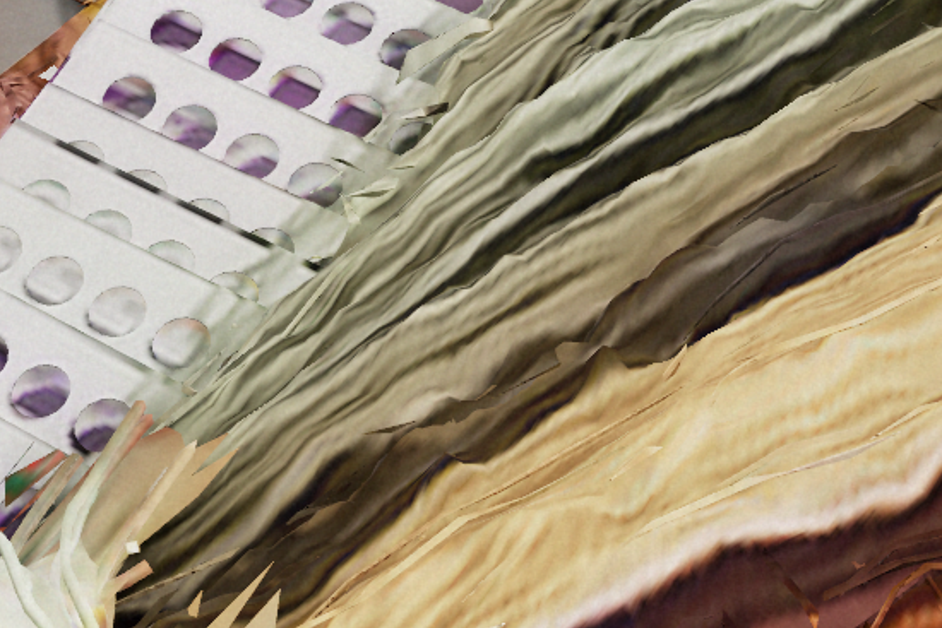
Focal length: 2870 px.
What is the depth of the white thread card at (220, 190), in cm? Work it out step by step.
True span ~ 6.5 cm
Edges: (32, 104), (340, 245)
Span in the image = sqrt((340 - 32)**2 + (245 - 104)**2) = 339 px
Depth = focal length * true span / span in the image = 2870 * 6.5 / 339 = 55.0 cm
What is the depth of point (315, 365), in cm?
47.7
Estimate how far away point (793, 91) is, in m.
0.513
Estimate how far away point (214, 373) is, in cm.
49.5
